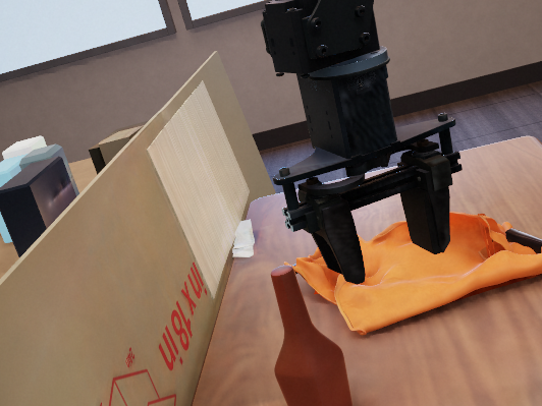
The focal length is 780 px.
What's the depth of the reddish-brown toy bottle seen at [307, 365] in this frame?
458 millimeters
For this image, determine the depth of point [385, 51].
365 millimeters
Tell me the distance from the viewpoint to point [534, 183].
754 millimeters
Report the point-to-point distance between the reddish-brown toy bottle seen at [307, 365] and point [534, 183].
394 millimeters
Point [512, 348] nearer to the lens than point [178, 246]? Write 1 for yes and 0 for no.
1
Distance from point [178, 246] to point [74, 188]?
116 millimeters
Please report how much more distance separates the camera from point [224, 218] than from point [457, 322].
265 millimeters
